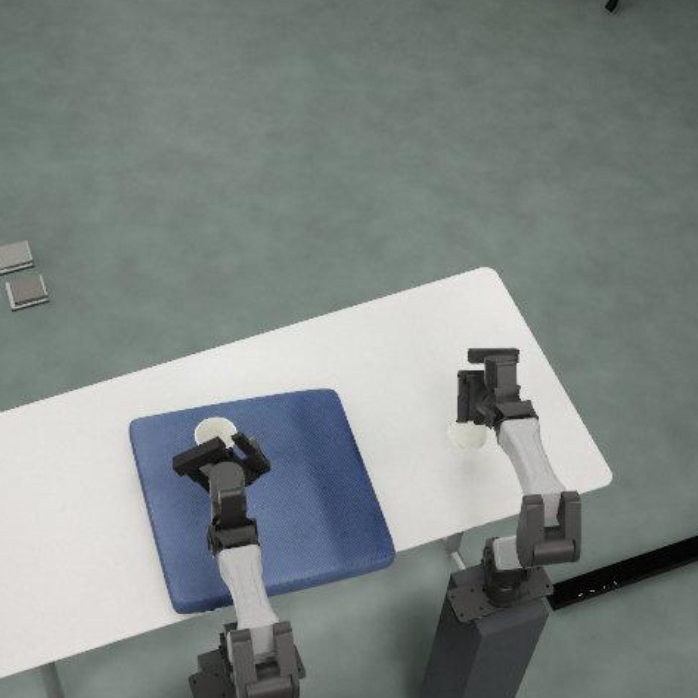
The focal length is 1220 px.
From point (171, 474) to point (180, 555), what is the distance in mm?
179

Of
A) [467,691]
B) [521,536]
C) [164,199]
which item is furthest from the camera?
[164,199]

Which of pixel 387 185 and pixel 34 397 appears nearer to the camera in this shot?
pixel 34 397

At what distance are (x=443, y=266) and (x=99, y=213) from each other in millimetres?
1093

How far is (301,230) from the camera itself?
3.87m

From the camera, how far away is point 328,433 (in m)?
2.41

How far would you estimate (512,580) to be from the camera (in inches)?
87.06

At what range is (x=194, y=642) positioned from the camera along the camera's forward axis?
9.657 feet

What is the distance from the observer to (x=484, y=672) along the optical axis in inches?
93.17

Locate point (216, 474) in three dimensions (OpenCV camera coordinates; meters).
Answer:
(-0.215, 0.203, 1.969)

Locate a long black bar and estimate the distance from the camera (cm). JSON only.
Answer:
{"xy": [695, 551], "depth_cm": 315.7}

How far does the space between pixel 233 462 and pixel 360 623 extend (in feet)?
3.53

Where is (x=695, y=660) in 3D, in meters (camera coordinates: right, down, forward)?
(0.863, 0.774, 2.995)

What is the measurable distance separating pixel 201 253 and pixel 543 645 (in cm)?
159.9

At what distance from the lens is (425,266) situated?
12.483 feet

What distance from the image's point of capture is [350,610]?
9.925ft

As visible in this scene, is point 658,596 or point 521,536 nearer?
point 521,536

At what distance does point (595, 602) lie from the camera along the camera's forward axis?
3.08 metres
